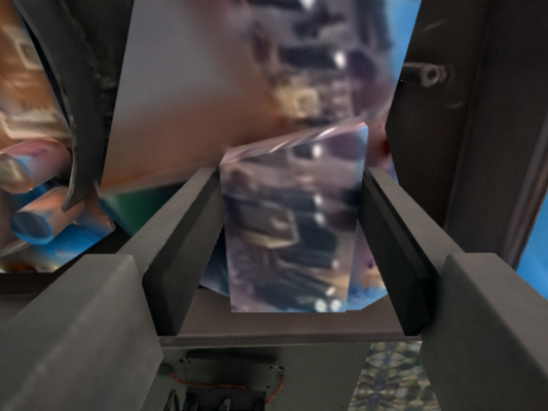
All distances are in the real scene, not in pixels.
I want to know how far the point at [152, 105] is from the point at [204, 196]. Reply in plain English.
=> The real-world distance between the point at [152, 105] and the point at [204, 196] is approximately 3.3 cm.
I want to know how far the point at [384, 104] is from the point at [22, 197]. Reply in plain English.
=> The real-world distance between the point at [384, 104] and the point at [22, 197] is approximately 14.1 cm.
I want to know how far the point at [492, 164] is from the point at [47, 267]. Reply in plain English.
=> The real-world distance between the point at [492, 164] and the point at [47, 267] is approximately 19.3 cm.
